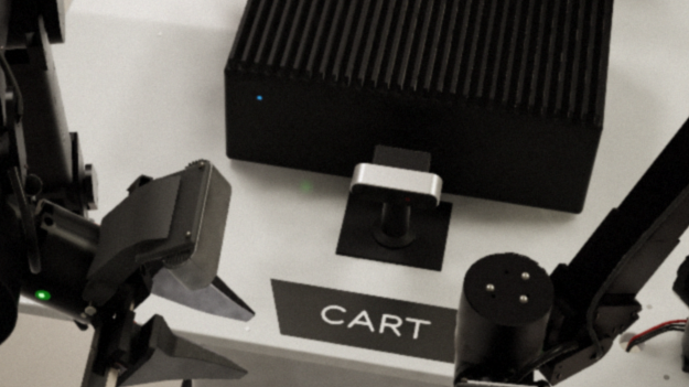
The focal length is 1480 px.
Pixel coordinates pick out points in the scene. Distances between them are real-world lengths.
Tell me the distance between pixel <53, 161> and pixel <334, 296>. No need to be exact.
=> 0.3 m
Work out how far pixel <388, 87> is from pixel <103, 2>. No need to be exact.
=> 0.4 m
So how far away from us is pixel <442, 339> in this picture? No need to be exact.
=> 1.3 m
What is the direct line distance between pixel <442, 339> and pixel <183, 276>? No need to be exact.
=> 0.5 m
